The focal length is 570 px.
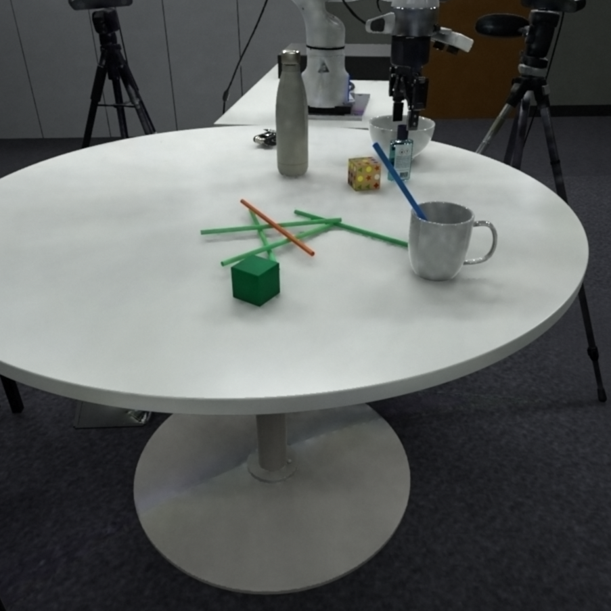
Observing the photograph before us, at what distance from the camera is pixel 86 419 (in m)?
1.660

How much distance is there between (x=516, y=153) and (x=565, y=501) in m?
0.937

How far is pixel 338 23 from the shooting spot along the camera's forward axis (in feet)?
5.304

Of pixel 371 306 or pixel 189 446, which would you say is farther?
pixel 189 446

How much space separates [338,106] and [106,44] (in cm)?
69.4

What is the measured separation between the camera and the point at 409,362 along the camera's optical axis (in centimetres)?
68.5

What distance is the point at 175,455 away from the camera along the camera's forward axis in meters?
1.527

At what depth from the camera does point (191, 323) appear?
0.756 meters

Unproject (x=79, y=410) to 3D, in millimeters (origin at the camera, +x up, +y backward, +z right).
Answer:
(-311, -1687, -670)

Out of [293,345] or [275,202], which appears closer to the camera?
[293,345]

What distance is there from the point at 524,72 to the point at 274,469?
4.009ft

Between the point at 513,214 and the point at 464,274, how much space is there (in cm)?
28.1

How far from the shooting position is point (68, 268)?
888 millimetres

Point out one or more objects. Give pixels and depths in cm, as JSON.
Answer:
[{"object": "green cube", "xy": [254, 285], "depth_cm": 77.8}, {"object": "patterned cube", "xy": [362, 177], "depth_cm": 116.9}, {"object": "grey metal bottle", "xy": [291, 88], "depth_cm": 116.2}, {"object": "grey mug", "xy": [438, 258], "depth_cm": 82.0}, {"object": "blue straw", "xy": [409, 197], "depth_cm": 79.1}]

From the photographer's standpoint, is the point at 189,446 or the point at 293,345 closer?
the point at 293,345

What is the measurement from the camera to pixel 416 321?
762 mm

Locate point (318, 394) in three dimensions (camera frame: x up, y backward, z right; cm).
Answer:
(-9.9, -63.6, 1.4)

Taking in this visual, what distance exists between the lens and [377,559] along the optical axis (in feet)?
4.195
